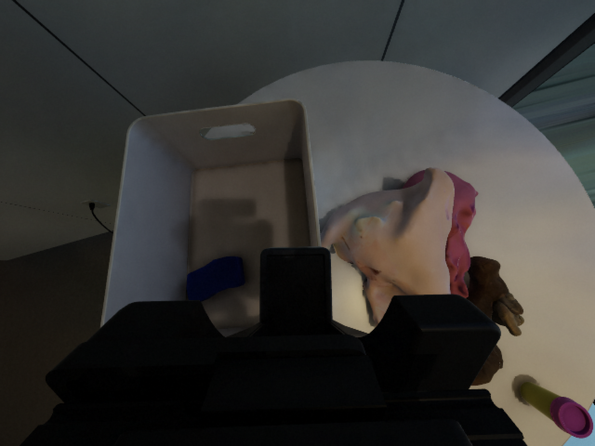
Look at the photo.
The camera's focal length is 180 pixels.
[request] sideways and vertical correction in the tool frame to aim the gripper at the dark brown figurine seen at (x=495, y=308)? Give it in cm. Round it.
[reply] right by 35 cm; down by 13 cm
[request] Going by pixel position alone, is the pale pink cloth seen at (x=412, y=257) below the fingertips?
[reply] nope
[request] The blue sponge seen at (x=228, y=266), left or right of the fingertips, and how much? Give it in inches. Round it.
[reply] left by 5 in
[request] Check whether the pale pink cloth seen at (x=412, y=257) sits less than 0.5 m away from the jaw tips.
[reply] yep
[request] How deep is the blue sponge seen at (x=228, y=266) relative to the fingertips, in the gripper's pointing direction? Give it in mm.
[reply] 199 mm
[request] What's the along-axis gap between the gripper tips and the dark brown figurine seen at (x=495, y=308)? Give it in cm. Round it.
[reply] 12 cm
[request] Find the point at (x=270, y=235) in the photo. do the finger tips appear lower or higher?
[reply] lower
